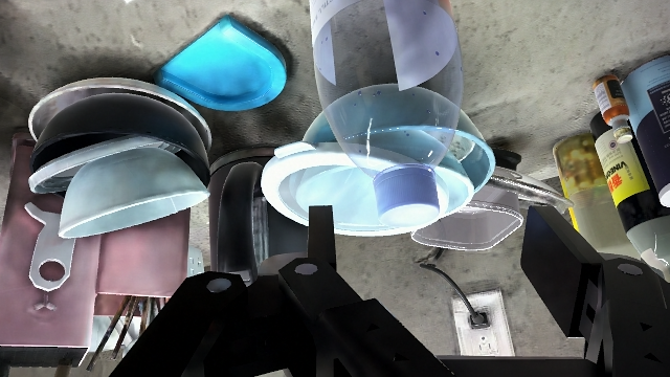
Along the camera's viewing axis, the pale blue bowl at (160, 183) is 50.7 centimeters out.
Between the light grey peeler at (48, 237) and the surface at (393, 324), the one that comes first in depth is the surface at (393, 324).
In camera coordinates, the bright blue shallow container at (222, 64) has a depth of 53.0 centimeters.
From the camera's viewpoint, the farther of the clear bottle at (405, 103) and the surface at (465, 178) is the surface at (465, 178).
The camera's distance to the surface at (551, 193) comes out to 62.0 centimeters.
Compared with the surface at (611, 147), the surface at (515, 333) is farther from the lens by 12.0 centimeters.
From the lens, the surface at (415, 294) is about 84.0 centimeters away.
